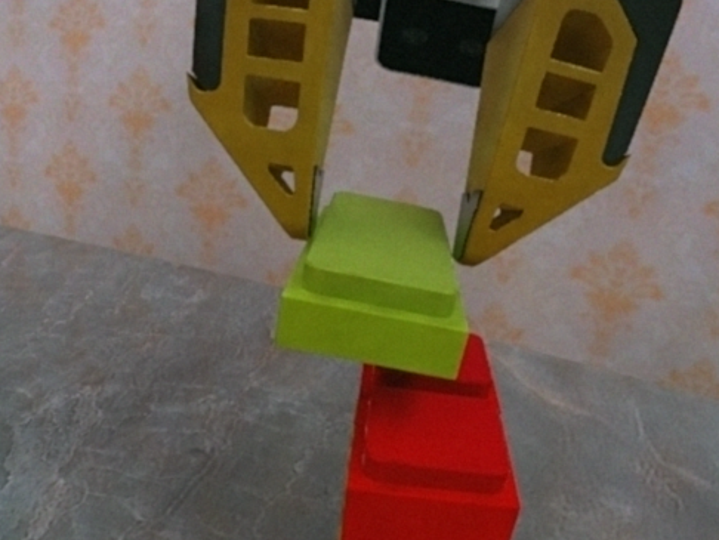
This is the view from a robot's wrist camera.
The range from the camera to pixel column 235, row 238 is 482 mm.
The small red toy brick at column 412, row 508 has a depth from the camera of 111 mm.
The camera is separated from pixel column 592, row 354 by 413 mm.
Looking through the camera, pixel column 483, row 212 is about 128 mm away.
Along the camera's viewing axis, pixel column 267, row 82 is 123 mm out.
